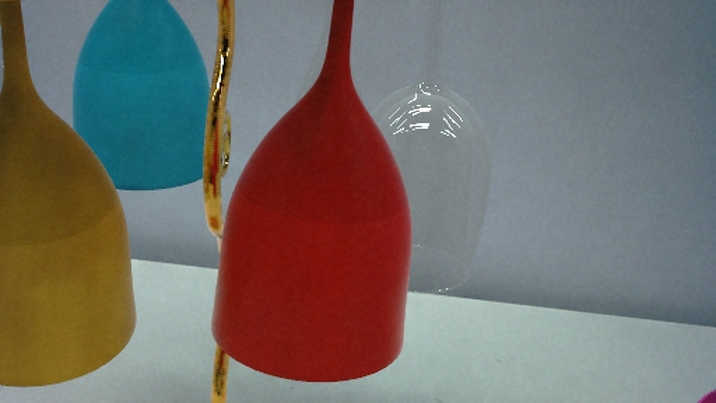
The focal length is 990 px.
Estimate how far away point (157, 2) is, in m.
0.546
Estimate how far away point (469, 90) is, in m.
0.777
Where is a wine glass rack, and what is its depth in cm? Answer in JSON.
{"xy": [227, 37], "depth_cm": 46.1}
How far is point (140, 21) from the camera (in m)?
0.538
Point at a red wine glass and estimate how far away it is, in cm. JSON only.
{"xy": [336, 256], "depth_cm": 37.4}
